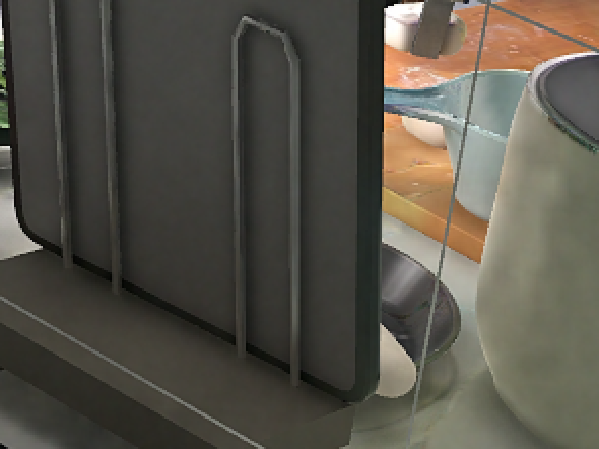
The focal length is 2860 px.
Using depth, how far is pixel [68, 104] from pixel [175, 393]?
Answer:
0.20 m.
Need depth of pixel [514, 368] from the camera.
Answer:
1.83 m.
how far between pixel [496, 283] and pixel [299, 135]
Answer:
0.24 m.
